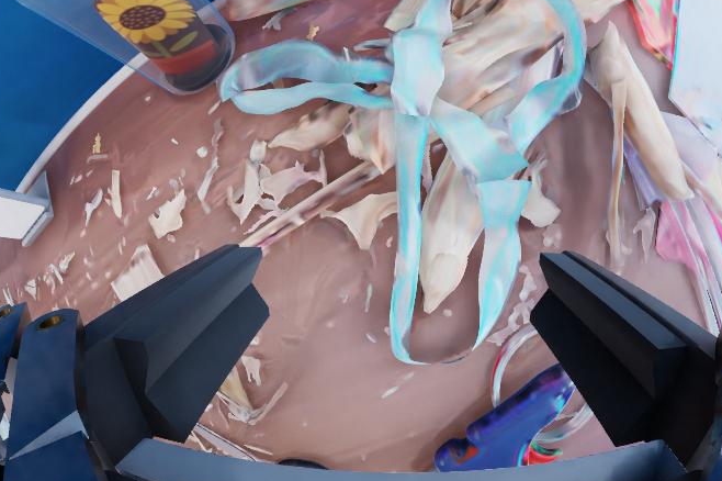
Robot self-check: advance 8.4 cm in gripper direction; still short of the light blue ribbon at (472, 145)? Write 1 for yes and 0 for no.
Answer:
0
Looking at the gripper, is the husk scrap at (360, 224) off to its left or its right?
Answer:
Left!
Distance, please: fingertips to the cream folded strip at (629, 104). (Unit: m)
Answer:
0.190 m, roughly.
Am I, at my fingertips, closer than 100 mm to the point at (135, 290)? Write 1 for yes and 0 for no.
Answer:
0
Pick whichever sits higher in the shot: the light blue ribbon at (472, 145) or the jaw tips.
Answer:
In the shot, the light blue ribbon at (472, 145) appears higher than the jaw tips.
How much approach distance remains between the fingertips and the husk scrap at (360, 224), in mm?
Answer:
90 mm more.
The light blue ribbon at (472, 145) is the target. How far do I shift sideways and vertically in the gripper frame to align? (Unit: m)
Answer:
Move 0.034 m to the right and 0.041 m up.
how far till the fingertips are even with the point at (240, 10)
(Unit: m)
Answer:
0.098 m more.
